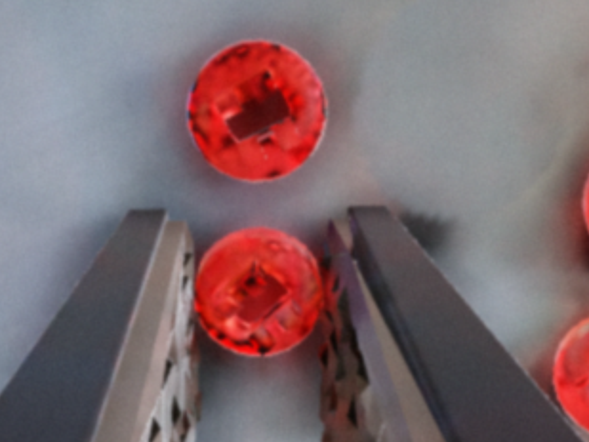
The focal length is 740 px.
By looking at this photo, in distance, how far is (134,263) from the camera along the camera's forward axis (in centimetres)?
6.1

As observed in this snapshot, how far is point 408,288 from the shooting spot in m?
0.06

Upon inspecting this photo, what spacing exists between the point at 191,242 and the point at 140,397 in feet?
0.11

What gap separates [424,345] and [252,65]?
3.2cm

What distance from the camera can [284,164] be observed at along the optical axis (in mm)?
71

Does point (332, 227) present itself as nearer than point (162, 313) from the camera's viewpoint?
No

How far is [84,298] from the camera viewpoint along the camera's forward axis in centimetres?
5.4

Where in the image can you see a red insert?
[218,296]

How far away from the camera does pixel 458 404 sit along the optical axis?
0.04 meters

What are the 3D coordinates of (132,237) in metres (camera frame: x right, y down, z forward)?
(-0.015, 0.001, 0.067)

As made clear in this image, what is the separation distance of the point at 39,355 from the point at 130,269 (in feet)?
0.05

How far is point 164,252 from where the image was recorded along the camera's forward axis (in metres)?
0.07

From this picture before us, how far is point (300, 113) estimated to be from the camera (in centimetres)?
6.9

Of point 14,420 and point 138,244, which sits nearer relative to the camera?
point 14,420

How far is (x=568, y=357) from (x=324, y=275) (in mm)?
27

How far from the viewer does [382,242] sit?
0.218ft

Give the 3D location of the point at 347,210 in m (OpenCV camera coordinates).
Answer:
(0.005, -0.001, 0.077)

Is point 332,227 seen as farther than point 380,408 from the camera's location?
Yes
